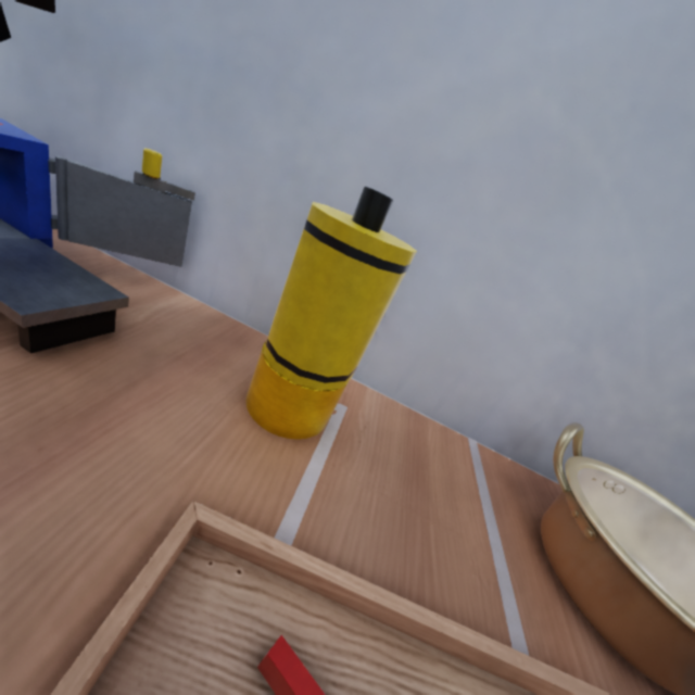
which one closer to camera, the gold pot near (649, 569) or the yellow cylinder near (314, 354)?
yellow cylinder
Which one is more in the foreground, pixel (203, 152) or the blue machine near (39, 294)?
blue machine near (39, 294)
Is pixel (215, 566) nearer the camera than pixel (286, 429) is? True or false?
true
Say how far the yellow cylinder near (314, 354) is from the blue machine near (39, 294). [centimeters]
20.7
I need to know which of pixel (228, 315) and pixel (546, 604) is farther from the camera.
pixel (228, 315)
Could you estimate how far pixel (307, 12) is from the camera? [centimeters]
25.2
